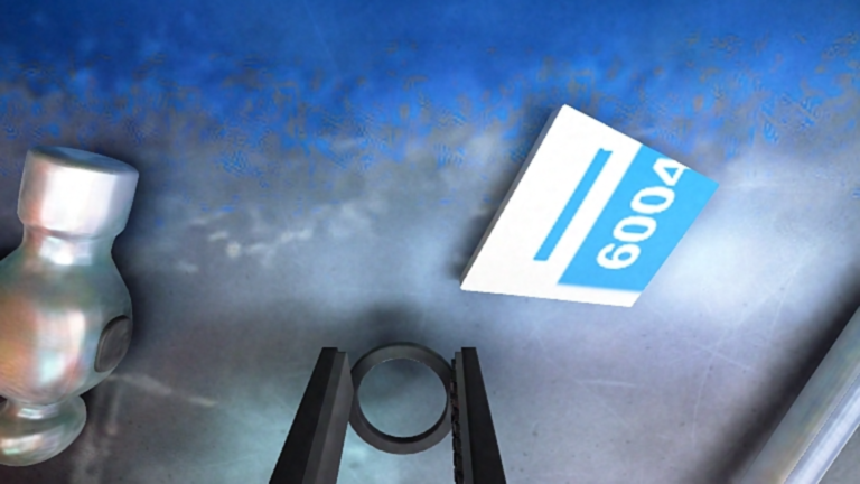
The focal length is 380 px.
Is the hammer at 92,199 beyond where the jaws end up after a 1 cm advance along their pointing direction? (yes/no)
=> Yes.
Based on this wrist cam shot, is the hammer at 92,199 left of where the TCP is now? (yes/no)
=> Yes.
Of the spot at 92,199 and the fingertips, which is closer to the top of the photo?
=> The spot at 92,199.
